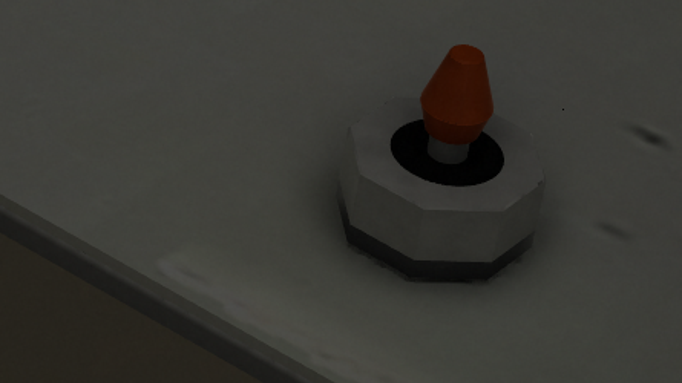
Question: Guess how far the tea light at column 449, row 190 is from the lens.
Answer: 56.4 cm

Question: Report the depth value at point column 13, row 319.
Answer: 55.3 cm

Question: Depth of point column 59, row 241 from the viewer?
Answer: 56.8 cm

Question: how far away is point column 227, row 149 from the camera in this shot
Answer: 58.8 cm

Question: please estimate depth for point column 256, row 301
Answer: 55.9 cm

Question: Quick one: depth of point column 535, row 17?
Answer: 63.1 cm

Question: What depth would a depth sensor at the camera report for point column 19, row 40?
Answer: 60.4 cm

